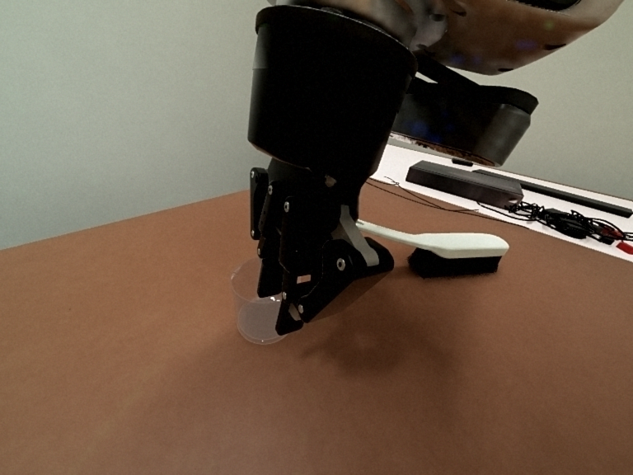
**Question:** Distance from camera: which is greater, the black bar near column 603, row 207 or the white brush near column 444, row 250?
**Answer:** The black bar is the more distant one.

**Question:** What's farther from the viewpoint: the dark rectangular box near column 460, row 181 or the spot at column 143, row 413?
**Answer:** My answer is the dark rectangular box near column 460, row 181.

**Question:** Quick check: how far is the dark rectangular box near column 460, row 181 from the black bar near column 603, row 207?
**Answer:** Approximately 49 cm.

**Question:** From where the camera is, is the spot at column 287, row 103 the more distant one compared to the spot at column 434, row 210? Write 1 for yes and 0 for no.
**Answer:** 0

